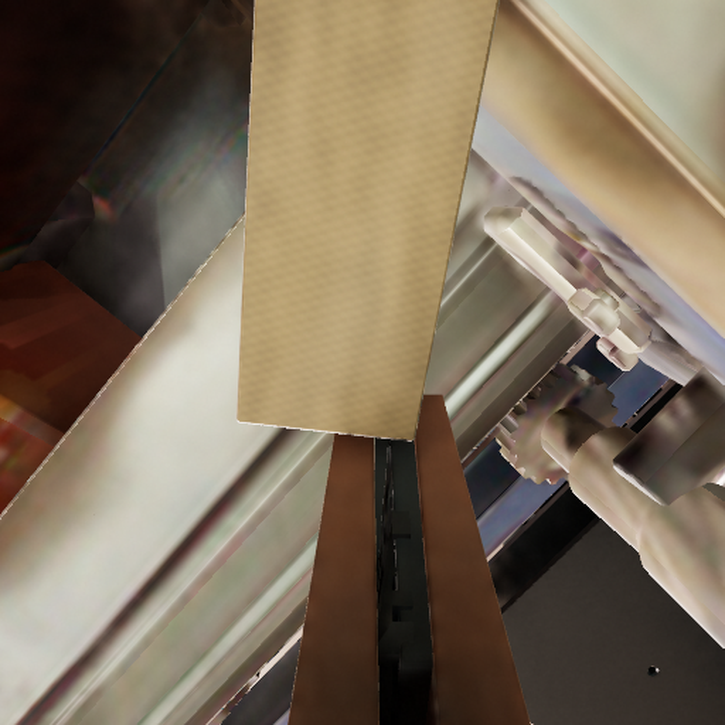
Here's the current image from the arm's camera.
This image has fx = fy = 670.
Looking at point (341, 223) and point (630, 654), the one further back is point (630, 654).
Looking at point (703, 381) and point (272, 326), the one further back is point (703, 381).
Looking at the flat hand file located at (358, 159) and point (643, 612), the one further back is point (643, 612).
The z-distance from the camera to point (392, 24) is 6.4 centimeters.
The camera's distance to point (341, 405) comes out to 7.7 centimeters.
The 3D distance between point (703, 381) and point (630, 654) comes to 61.8 centimeters.
The distance from point (643, 612) to the flat hand file located at (358, 159) is 77.0 centimeters.
